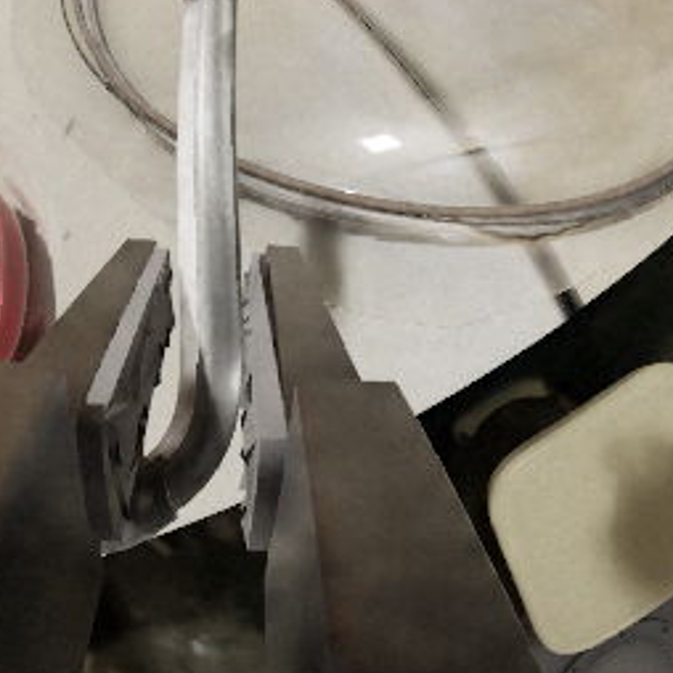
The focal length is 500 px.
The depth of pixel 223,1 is 6.7 cm.
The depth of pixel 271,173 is 17.6 cm.
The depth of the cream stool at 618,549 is 50.3 cm.
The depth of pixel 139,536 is 6.1 cm.
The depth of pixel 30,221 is 19.9 cm.
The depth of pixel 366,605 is 1.9 cm.
